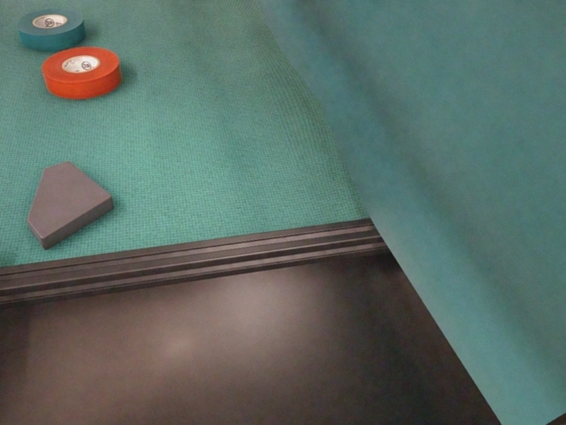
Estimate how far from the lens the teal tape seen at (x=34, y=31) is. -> 599 millimeters
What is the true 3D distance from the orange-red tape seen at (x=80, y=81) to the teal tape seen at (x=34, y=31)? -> 131 millimeters
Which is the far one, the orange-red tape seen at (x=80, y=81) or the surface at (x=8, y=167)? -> the orange-red tape seen at (x=80, y=81)
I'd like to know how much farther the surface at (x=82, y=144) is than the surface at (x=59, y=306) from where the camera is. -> 128 millimeters
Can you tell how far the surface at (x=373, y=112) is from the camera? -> 441 millimeters
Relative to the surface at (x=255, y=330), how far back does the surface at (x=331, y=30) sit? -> 182 millimeters
